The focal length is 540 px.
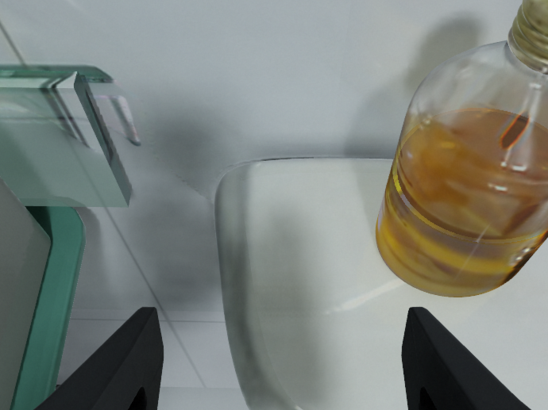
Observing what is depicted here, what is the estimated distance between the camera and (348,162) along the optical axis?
0.312m

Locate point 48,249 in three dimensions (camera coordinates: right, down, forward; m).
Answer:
(-0.140, 0.028, 0.336)

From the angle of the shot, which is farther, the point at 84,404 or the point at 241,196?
the point at 241,196

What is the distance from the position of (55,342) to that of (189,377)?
608 millimetres

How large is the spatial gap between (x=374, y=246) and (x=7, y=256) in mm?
194

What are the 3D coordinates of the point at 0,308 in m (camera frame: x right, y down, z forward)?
(-0.141, 0.053, 0.279)

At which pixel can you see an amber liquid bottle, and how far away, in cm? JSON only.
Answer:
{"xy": [437, 235], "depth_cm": 22.2}

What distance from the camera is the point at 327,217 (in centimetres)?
29.2

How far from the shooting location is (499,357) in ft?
0.832

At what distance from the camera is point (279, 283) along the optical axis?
0.273 metres

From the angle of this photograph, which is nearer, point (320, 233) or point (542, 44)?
point (542, 44)

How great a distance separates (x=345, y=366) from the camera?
0.827 feet

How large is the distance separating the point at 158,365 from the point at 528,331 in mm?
214

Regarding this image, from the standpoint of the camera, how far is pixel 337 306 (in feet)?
0.876

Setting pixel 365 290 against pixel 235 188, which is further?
pixel 235 188

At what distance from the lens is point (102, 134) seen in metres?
0.298

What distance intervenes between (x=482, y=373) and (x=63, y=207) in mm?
328

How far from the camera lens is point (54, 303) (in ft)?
1.068
